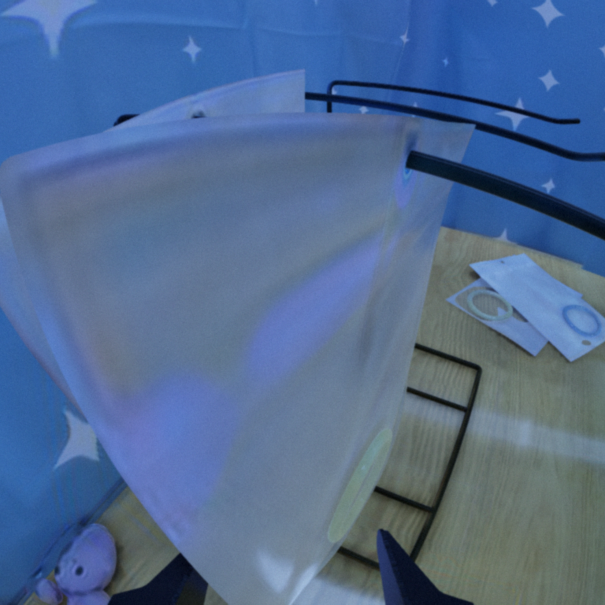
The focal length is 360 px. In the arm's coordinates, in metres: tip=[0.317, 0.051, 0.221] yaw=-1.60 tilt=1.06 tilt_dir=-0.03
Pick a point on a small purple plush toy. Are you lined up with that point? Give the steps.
Small purple plush toy: at (85, 575)
Going straight down, the gripper lands at: (305, 601)
Offset right in the picture ≈ -0.166 m
Offset up in the picture ≈ -0.011 m (measured parallel to the ground, though from here the point appears above the landing spot)
Picture right, in the arm's axes = (cos(yaw), sin(yaw)) = (cos(-1.60), sin(-1.60)) = (-0.029, -1.000)
Picture up, in the arm's axes = (-sin(yaw), cos(yaw)) = (1.000, -0.029)
Move = offset right × picture right + offset up × picture up = -0.166 × (-0.029, -1.000) + (-0.011) × (1.000, -0.029) = (-0.006, 0.166) m
New position = tip + move = (0.317, 0.051) + (-0.006, 0.166) = (0.311, 0.217) m
Distance to move = √((-0.006)² + 0.166²) = 0.166 m
Lined up (within 0.02 m)? 0.166 ≥ 0.02, so no
